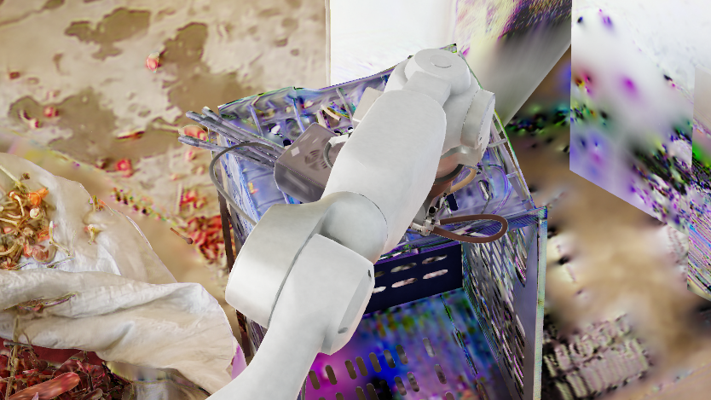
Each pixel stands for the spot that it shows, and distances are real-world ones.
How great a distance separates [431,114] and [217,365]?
0.446 metres

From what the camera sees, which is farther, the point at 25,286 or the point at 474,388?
the point at 474,388

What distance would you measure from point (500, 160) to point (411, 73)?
461mm

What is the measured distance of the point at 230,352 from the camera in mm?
2543

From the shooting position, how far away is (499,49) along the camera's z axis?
320.5 cm

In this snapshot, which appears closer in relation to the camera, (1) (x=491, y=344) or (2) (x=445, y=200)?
(2) (x=445, y=200)

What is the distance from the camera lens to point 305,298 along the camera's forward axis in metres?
1.992

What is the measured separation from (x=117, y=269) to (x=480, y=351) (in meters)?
0.593

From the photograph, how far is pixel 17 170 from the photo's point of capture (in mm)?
2724

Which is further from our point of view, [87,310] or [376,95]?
[87,310]

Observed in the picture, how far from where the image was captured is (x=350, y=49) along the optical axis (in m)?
3.189

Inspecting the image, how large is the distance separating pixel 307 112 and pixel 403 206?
63.2 cm

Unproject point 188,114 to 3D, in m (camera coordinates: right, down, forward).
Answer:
(-0.192, -0.098, 2.768)

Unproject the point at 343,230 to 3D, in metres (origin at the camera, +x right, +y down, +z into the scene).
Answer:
(-0.010, 0.027, 2.079)

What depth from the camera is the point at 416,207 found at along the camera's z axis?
221.5 cm

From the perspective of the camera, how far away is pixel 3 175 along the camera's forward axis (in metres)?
2.714

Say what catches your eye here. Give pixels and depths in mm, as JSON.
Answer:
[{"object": "brown scissors", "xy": [490, 217], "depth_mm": 2618}, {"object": "blue plastic crate", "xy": [430, 300], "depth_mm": 3117}]

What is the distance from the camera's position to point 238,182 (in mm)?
2732
